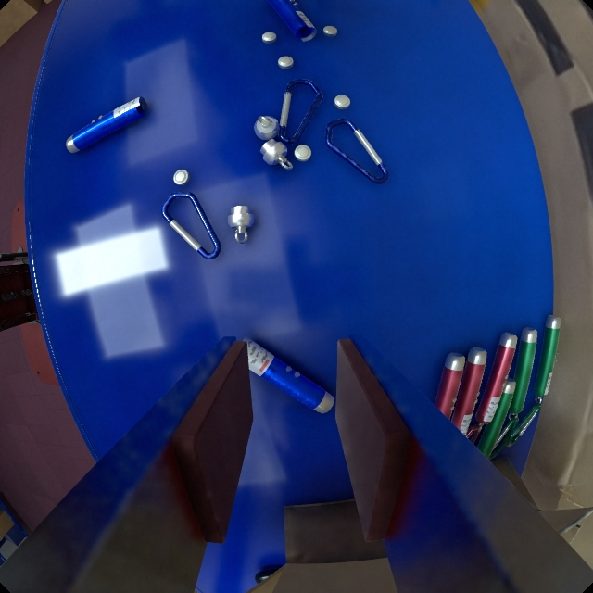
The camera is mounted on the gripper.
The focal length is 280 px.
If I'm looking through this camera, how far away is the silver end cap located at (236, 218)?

About 0.13 meters.

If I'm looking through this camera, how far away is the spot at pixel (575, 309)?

About 0.14 meters.

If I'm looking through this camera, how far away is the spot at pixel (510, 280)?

About 0.15 meters.

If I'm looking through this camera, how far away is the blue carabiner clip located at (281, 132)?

About 0.14 meters.

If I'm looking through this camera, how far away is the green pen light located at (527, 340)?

About 0.15 meters.

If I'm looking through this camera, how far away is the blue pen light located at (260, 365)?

About 0.14 meters.

